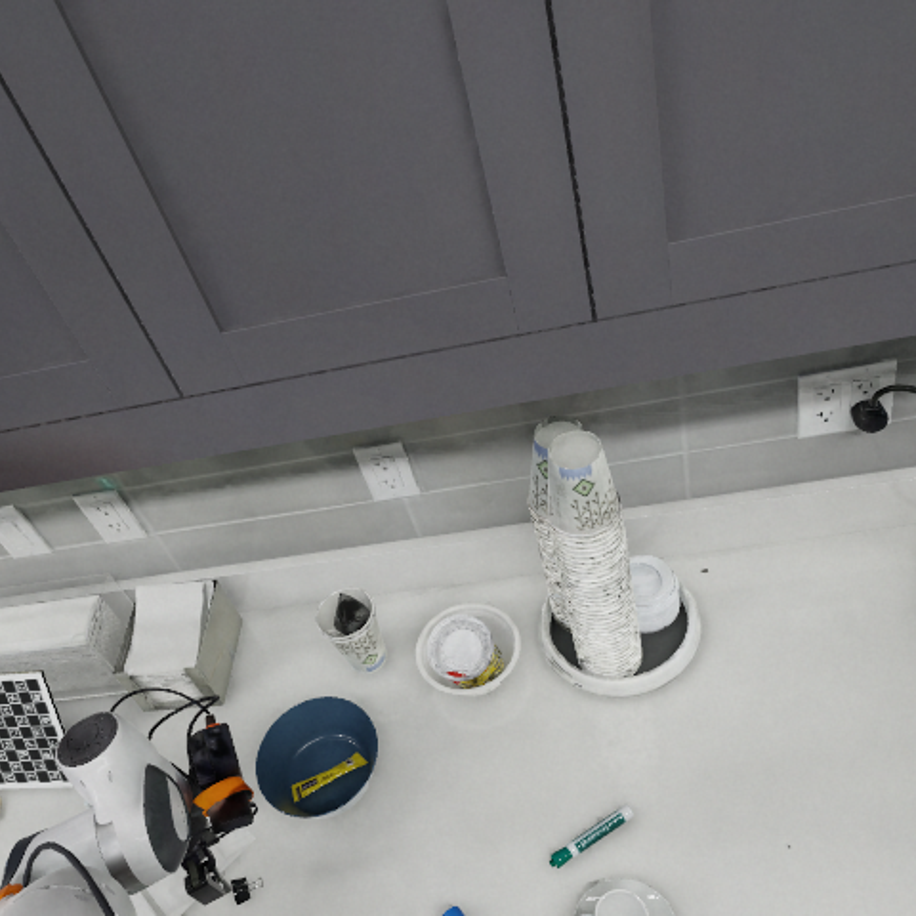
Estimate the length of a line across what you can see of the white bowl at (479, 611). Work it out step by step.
Real span ~ 15.4 cm
Edge pixels: (416, 649), (520, 649)
Span in the image = 520 - 416 = 104 px
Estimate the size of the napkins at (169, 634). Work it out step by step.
Real span ~ 14.5 cm
Edge pixels: (166, 673), (174, 584)
Span in the image = sqrt((174 - 166)**2 + (673 - 584)**2) = 89 px
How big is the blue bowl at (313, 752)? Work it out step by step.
Real span ~ 16.2 cm
Edge pixels: (316, 698), (316, 818)
Span in the image = 818 - 698 = 120 px
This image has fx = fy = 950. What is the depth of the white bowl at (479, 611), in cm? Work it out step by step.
Distance from the camera = focal length * real span / span in the image = 950 * 15.4 / 104 = 140.7 cm
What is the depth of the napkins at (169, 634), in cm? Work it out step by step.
Distance from the camera = focal length * real span / span in the image = 950 * 14.5 / 89 = 154.8 cm
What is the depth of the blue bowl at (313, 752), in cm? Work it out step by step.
Distance from the camera = focal length * real span / span in the image = 950 * 16.2 / 120 = 128.2 cm
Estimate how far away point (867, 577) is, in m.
1.339
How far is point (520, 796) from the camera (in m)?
1.255
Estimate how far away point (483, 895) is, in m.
1.181
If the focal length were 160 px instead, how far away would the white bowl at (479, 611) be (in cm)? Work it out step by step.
Distance from the camera = focal length * real span / span in the image = 160 * 15.4 / 104 = 23.7 cm
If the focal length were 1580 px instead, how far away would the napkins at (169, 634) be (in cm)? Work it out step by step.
Distance from the camera = focal length * real span / span in the image = 1580 * 14.5 / 89 = 257.4 cm
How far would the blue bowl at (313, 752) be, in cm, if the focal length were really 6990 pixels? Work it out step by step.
Distance from the camera = focal length * real span / span in the image = 6990 * 16.2 / 120 = 943.6 cm
